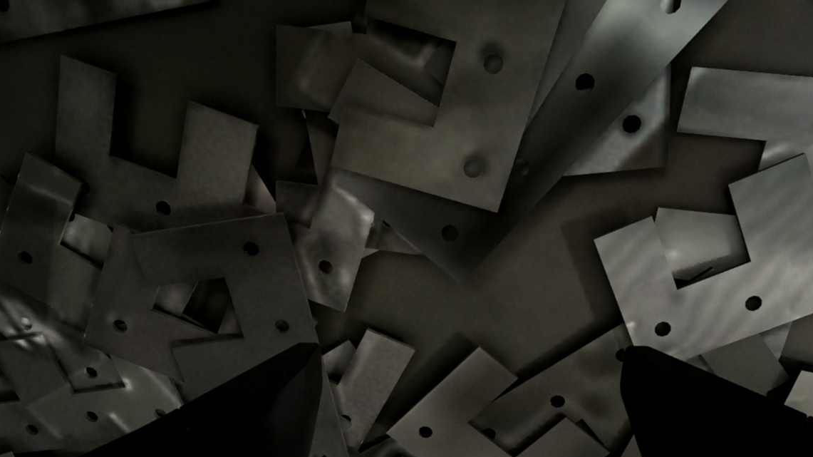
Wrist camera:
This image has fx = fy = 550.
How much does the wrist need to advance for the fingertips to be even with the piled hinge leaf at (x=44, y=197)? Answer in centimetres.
7.1
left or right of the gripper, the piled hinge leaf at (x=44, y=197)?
left
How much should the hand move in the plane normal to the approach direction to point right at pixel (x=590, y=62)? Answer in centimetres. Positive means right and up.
[+3.4, +5.9]
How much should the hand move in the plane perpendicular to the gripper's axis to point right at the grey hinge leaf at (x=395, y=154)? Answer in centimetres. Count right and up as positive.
[-1.8, +3.5]
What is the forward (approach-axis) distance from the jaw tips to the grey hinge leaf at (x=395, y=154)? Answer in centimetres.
5.7
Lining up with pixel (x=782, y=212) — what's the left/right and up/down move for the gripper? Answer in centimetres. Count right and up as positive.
[+9.3, +1.8]
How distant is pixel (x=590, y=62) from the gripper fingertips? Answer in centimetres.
8.9
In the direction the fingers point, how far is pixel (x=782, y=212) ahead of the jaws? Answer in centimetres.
6.0
